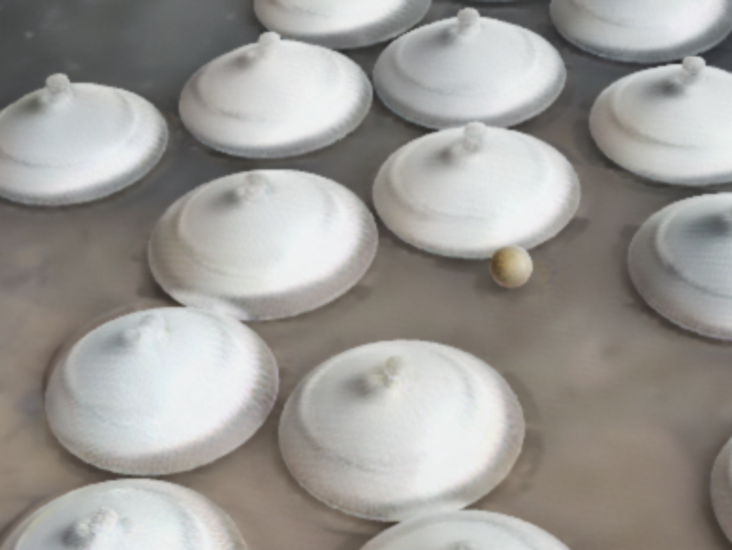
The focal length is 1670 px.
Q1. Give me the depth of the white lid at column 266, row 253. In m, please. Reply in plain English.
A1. The depth is 0.224 m.

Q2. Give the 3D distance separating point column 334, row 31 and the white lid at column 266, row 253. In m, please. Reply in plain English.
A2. Around 0.060 m, point to point.

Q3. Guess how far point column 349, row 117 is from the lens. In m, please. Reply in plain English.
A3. About 0.254 m from the camera.

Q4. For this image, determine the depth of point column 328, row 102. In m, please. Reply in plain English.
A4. Roughly 0.254 m.

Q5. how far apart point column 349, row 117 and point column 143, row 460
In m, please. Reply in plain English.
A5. Straight line: 0.073 m.

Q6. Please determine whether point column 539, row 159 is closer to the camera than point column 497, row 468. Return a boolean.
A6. false

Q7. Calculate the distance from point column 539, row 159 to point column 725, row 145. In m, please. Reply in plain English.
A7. approx 0.027 m

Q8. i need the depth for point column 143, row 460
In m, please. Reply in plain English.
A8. Its depth is about 0.202 m.

